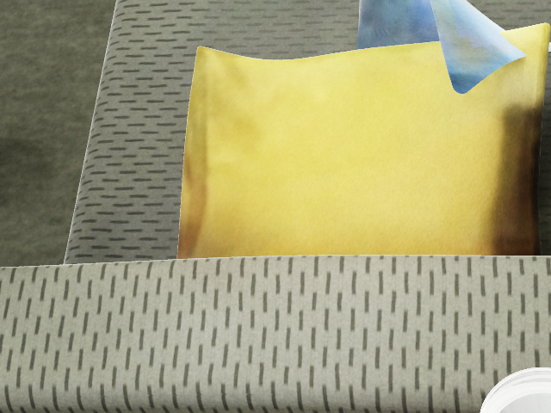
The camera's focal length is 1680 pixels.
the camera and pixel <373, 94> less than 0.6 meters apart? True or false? False
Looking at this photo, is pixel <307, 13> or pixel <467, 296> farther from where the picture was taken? Pixel <307, 13>
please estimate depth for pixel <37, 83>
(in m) 2.19 meters
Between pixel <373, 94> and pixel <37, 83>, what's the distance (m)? 0.99 meters
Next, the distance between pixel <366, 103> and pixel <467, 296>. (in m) 0.22 meters
